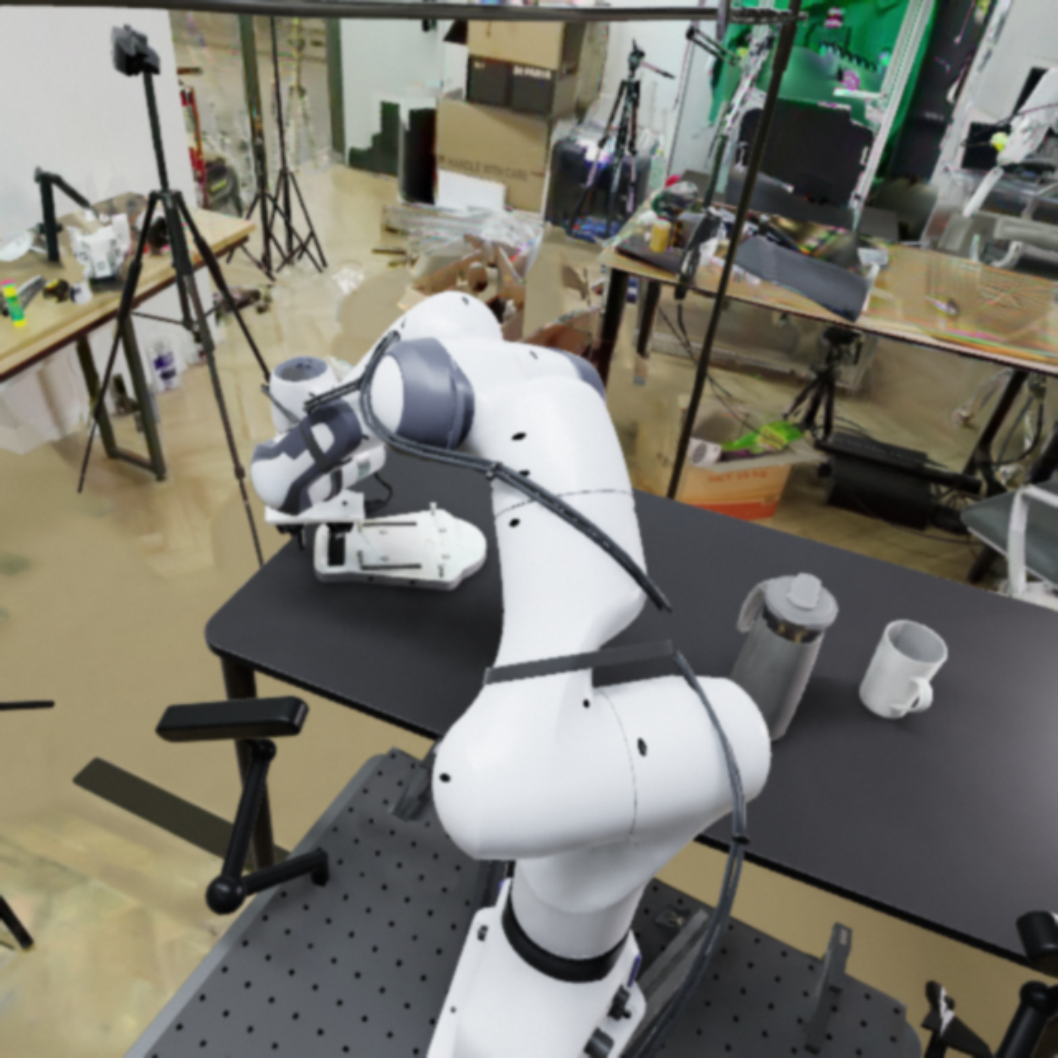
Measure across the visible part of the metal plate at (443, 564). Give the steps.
Real span ≈ 28.1 cm
Opposite edges: (315, 537), (485, 549)
Span in pixels = √((485 − 315)² + (549 − 537)²) = 170 px
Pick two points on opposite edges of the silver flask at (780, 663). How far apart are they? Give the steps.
Real span ≈ 8.8 cm
Opposite edges: (742, 651), (809, 673)
Span in pixels = √((809 − 742)² + (673 − 651)²) = 71 px
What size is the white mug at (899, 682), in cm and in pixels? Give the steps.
Real span ≈ 14.2 cm
Opposite edges: (885, 717), (924, 626)
Span in pixels = √((924 − 885)² + (717 − 626)²) = 99 px
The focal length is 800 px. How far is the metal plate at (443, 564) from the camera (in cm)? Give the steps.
Distance from the camera = focal length × real span ÷ span in pixels = 800 × 28.1 ÷ 170 = 132.2 cm
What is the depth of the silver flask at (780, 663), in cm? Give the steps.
Distance from the camera = focal length × real span ÷ span in pixels = 800 × 8.8 ÷ 71 = 99.2 cm
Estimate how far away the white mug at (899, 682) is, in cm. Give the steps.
Distance from the camera = focal length × real span ÷ span in pixels = 800 × 14.2 ÷ 99 = 114.7 cm
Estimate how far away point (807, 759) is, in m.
1.089
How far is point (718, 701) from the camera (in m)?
0.585
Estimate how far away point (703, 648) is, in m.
1.235
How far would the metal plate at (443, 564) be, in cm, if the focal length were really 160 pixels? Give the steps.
Distance from the camera = focal length × real span ÷ span in pixels = 160 × 28.1 ÷ 170 = 26.4 cm
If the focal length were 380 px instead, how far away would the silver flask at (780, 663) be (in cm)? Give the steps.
Distance from the camera = focal length × real span ÷ span in pixels = 380 × 8.8 ÷ 71 = 47.1 cm
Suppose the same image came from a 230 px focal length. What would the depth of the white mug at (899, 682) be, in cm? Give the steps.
Distance from the camera = focal length × real span ÷ span in pixels = 230 × 14.2 ÷ 99 = 33.0 cm
